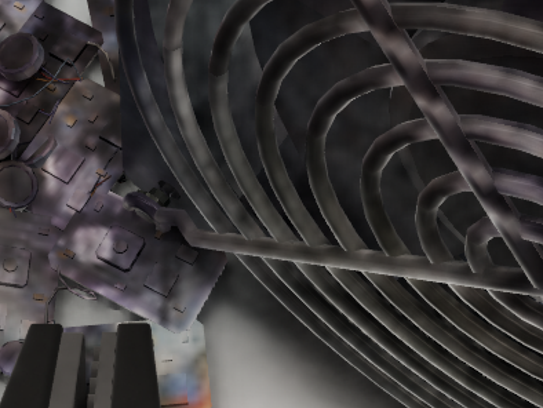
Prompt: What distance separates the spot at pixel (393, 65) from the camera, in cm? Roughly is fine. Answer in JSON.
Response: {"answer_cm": 11}

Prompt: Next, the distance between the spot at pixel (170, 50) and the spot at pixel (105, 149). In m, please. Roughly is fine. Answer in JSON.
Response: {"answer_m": 0.06}

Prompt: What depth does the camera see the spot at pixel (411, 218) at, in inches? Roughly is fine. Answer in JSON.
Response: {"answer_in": 6}

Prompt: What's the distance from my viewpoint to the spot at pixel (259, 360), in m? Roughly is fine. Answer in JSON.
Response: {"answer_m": 0.18}

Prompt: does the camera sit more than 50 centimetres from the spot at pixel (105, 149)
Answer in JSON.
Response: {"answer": false}

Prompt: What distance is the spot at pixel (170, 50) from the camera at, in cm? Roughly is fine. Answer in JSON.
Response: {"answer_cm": 13}

